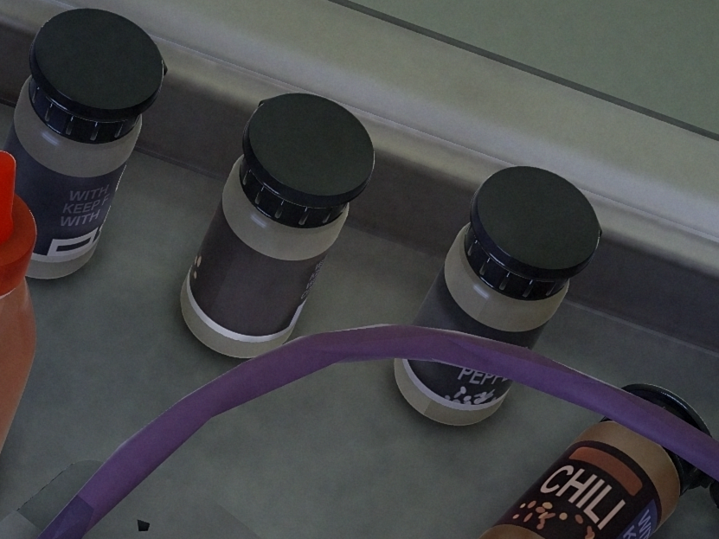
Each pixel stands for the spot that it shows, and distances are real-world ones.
I want to know how far pixel (45,120) is from pixel (108,304).
Answer:
About 9 centimeters.
Guess how far pixel (336,511) is from the lens.
Answer:
About 102 centimeters.
Quick check: how far is pixel (336,511) from pixel (435,310)?
Answer:
About 8 centimeters.
So how far is pixel (80,144) from pixel (506,310)?
Answer:
About 15 centimeters.
the depth at pixel (45,120)?
Answer:
About 99 centimeters.
So how far away from us is pixel (428,434) in this picture?
Answer:
About 106 centimeters.
Depth reading at pixel (435,310)?
Answer:
About 103 centimeters.
